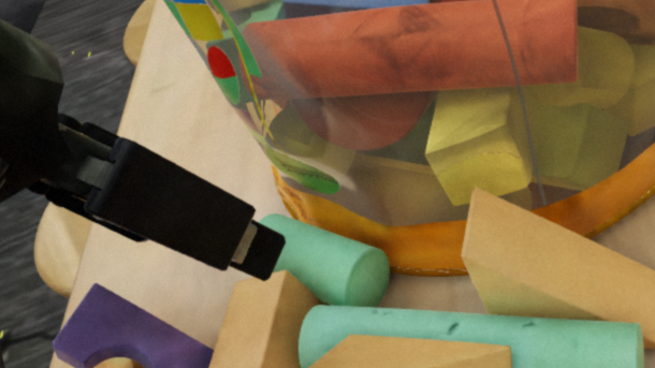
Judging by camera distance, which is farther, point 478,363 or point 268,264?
point 268,264

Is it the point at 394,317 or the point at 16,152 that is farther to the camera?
the point at 394,317

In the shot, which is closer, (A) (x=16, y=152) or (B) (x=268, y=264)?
(A) (x=16, y=152)

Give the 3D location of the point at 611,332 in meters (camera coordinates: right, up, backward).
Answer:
(0.115, -0.060, -0.289)

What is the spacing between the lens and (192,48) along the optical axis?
640 mm

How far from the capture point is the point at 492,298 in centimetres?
31.6

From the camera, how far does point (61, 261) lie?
102.8 cm

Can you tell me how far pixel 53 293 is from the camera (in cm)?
211.6

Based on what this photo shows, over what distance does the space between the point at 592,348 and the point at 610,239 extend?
0.290 feet

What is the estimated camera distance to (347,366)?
292 millimetres

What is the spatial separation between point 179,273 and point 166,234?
221 millimetres

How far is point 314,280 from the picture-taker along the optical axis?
14.64 inches

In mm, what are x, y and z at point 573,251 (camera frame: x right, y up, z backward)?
(110, -30, -318)

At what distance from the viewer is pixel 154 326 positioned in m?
0.364

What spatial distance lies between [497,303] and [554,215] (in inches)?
2.19

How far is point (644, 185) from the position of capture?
355 millimetres

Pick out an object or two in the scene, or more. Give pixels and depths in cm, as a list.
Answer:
- purple block [104,336]: 35.5 cm
- yellow block [497,180]: 32.9 cm

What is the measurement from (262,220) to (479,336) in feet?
0.488
